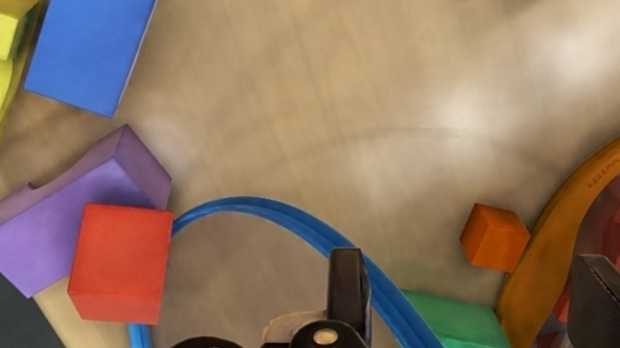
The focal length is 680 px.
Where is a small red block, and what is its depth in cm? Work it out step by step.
Location: (118, 290)
Edges: (74, 257), (165, 270)
Size in the image = √((165 − 74)² + (270 − 257)²) = 92 px
Physical size ≈ 3.6 cm
Distance from the camera = focal length × physical size ÷ size in the image = 680 × 3.6 ÷ 92 = 26.6 cm
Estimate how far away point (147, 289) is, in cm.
27.6
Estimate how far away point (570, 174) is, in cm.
36.7
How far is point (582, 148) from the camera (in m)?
0.365
